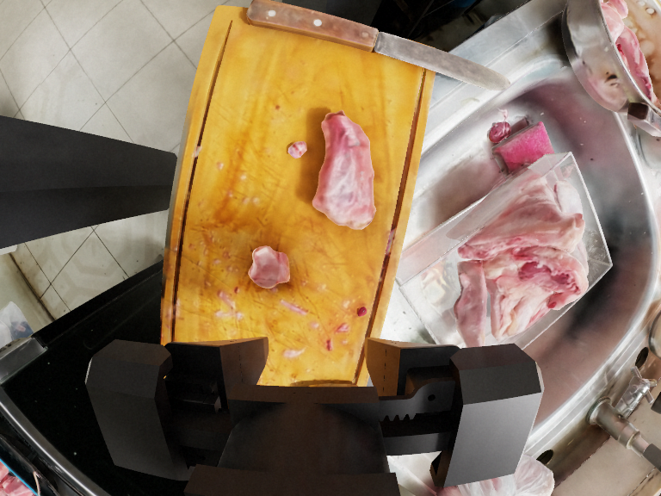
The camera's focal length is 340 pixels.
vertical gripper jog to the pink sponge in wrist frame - Up 16.3 centimetres.
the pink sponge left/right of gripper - Right.
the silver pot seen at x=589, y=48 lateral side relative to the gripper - Right.
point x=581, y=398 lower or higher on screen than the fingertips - Lower.
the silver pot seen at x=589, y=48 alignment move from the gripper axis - Right 23.8 centimetres, up 23.3 centimetres.
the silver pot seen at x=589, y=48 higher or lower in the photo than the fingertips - Higher.
